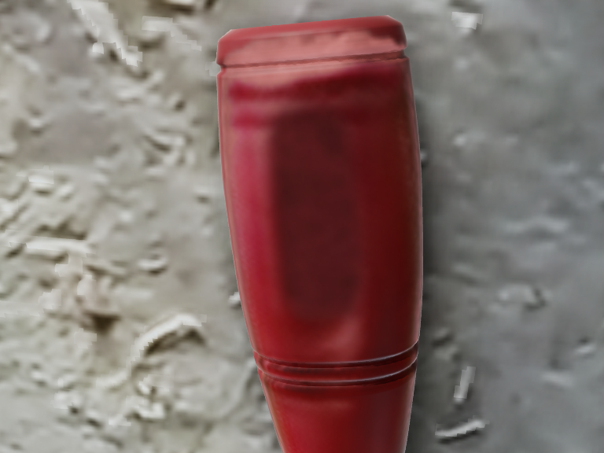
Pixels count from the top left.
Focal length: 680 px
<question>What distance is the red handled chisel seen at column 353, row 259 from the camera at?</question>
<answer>0.120 m</answer>
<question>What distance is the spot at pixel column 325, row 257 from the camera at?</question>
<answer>0.120 m</answer>
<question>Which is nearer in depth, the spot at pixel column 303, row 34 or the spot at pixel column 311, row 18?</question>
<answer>the spot at pixel column 303, row 34</answer>
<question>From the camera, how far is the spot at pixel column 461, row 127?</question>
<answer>0.139 m</answer>
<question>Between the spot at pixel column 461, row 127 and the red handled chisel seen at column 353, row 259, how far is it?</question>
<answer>0.040 m</answer>
